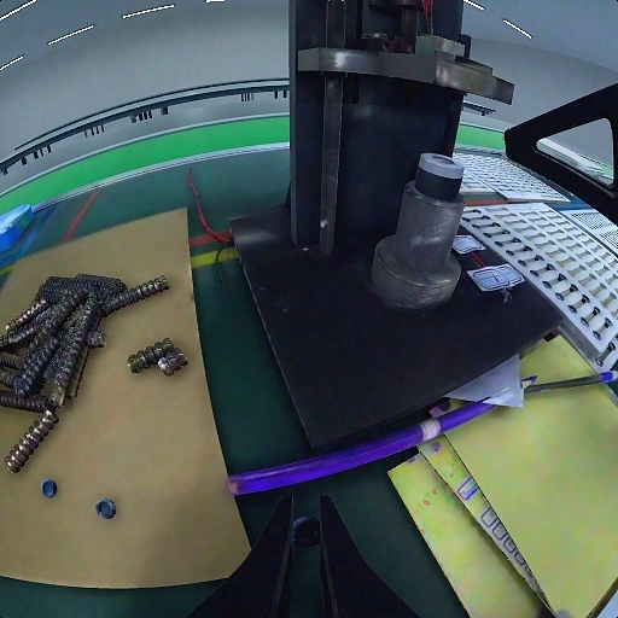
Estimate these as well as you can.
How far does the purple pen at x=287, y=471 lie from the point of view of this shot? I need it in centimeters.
11.3 cm.
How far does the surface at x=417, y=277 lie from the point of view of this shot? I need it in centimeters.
16.9 cm.
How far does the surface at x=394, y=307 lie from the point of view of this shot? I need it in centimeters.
17.8 cm.
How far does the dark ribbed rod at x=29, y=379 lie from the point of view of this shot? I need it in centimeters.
12.6 cm.
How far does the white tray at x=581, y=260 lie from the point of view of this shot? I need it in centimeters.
23.5 cm.
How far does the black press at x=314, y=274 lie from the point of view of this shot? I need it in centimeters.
19.9 cm.
